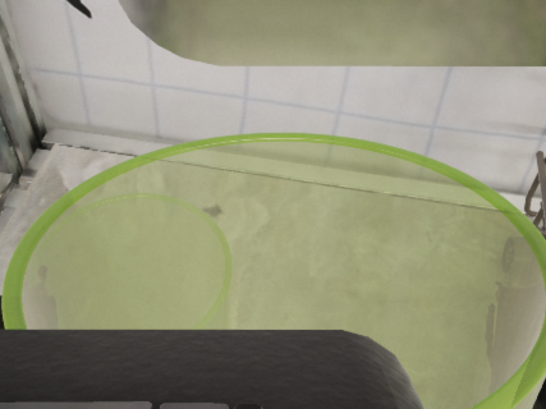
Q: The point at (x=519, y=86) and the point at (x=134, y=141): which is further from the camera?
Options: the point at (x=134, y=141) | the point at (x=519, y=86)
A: the point at (x=134, y=141)
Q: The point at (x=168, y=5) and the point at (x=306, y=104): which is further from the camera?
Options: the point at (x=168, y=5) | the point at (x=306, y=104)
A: the point at (x=306, y=104)
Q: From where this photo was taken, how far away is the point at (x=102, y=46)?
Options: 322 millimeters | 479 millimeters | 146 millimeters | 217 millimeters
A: 479 millimeters
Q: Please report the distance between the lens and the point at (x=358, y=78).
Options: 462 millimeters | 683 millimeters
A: 462 millimeters
